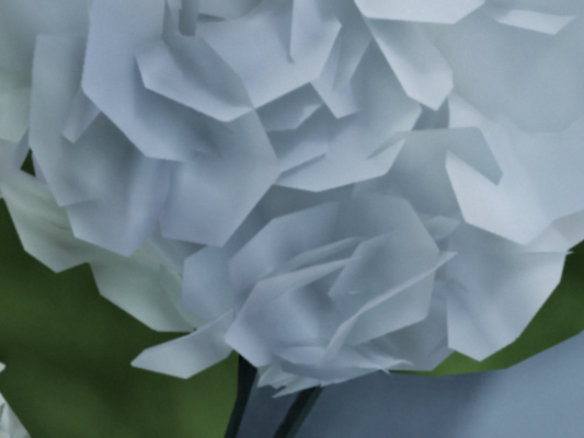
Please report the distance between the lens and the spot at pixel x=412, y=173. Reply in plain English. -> It's 6.1 cm away.
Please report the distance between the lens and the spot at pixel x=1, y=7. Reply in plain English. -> It's 6.4 cm away.
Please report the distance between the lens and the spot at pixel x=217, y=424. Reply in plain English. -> It's 10.5 cm away.
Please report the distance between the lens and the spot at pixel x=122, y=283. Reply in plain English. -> It's 7.8 cm away.
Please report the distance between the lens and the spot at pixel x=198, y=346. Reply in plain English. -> It's 7.3 cm away.
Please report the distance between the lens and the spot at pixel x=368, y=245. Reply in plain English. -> It's 6.1 cm away.
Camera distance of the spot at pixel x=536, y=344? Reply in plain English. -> Its depth is about 10.5 cm.
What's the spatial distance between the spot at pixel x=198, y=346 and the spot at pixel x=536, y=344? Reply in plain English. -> Around 5.1 cm.
